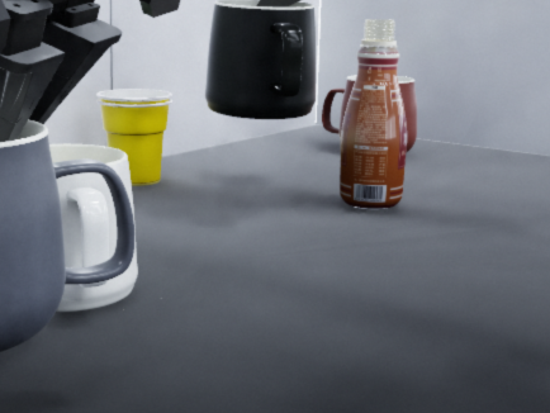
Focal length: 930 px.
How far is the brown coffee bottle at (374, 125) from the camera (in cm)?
81.2
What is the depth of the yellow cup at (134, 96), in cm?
90.4
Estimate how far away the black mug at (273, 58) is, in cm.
76.5
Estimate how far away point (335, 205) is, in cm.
84.7
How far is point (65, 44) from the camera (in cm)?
40.1
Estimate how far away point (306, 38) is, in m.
0.751
